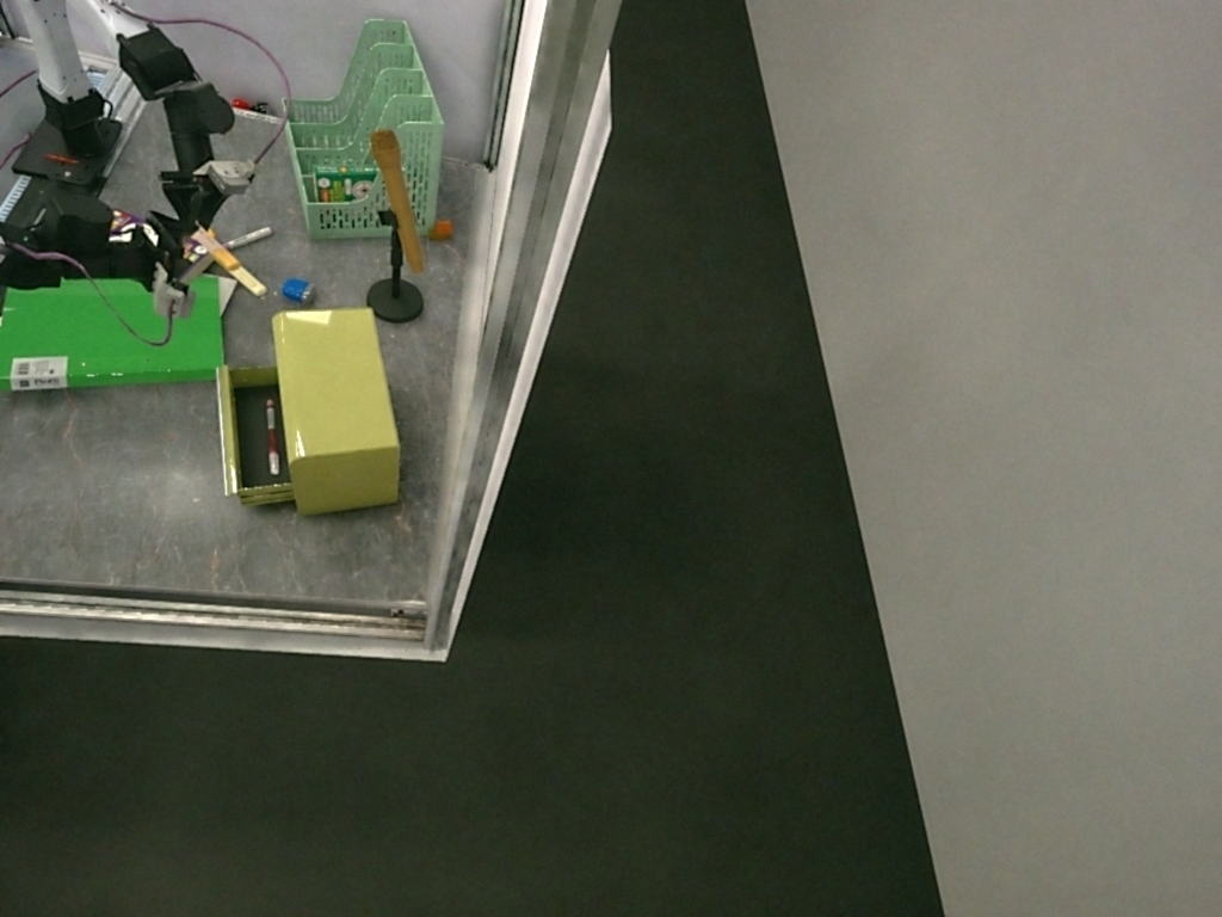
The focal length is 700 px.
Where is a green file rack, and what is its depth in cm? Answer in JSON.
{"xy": [407, 71], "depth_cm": 137.8}
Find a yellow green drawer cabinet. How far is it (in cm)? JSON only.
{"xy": [323, 385], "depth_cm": 107.3}
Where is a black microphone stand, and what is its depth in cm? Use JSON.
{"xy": [400, 293], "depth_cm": 141.5}
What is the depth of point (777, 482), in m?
2.45
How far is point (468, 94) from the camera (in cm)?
161.0
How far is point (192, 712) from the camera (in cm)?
162.2
